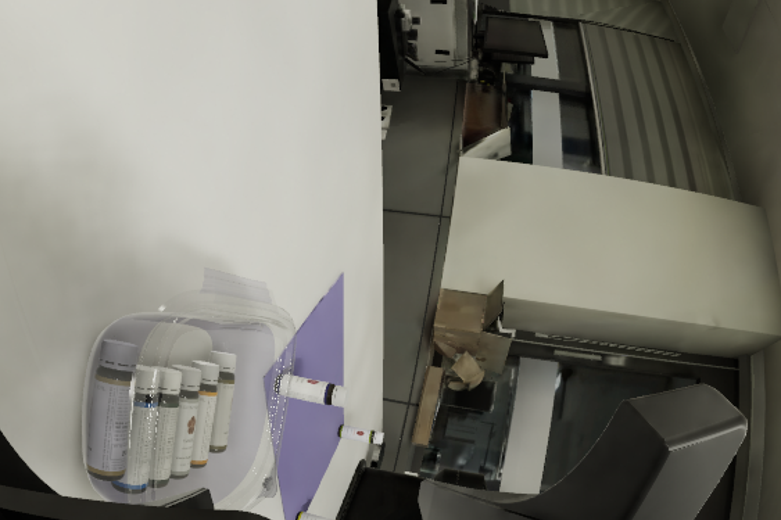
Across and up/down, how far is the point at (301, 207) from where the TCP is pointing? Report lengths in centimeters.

Left: 0.7 centimeters, then up: 0.6 centimeters.

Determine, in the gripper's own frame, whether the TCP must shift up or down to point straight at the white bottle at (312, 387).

Down.

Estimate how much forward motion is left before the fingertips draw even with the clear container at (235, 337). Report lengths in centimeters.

12.9 centimeters.

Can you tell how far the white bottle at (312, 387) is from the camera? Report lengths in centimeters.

46.5 centimeters.

